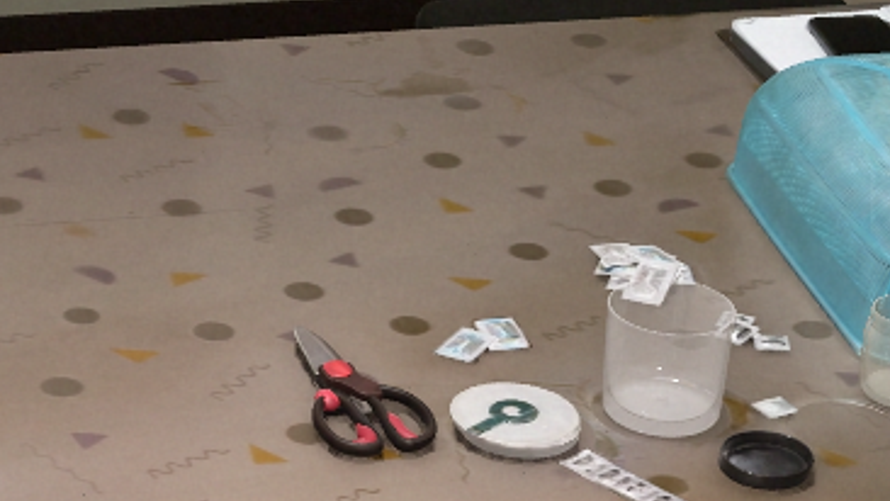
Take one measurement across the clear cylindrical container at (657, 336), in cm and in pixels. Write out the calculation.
True size ≈ 9.3 cm
Opposite edges: (605, 349), (726, 366)
Size in pixels = √((726 - 605)² + (366 - 349)²) = 122 px
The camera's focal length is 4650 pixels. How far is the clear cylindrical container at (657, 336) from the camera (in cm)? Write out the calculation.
Depth = focal length · true size / size in pixels = 4650 · 9.3 / 122 = 354.5 cm
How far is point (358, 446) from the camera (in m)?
3.480
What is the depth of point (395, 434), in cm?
350.0
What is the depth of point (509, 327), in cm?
369.4
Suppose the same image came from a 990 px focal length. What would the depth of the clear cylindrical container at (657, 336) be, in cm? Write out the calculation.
Depth = focal length · true size / size in pixels = 990 · 9.3 / 122 = 75.5 cm
